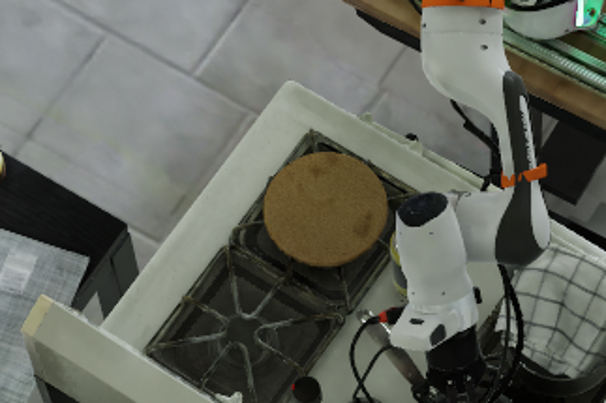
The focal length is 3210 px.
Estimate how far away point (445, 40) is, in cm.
427.1
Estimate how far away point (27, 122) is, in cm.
578.2
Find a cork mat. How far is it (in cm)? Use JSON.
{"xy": [319, 190], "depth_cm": 467.3}
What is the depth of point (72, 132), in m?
5.774
